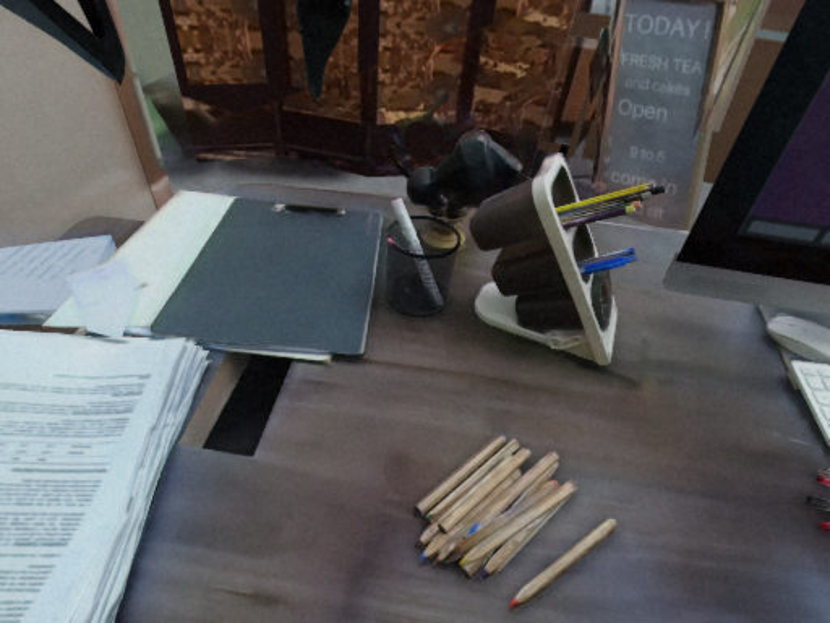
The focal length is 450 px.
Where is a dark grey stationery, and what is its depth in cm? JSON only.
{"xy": [263, 252], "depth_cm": 62.6}
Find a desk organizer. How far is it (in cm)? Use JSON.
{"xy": [584, 305], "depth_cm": 49.1}
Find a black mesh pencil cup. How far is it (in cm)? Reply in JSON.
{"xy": [407, 286], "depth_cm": 54.5}
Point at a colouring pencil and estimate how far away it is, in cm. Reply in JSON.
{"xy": [475, 524], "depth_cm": 37.0}
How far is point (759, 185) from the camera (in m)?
0.464
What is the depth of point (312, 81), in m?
0.219
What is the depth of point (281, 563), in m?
0.351
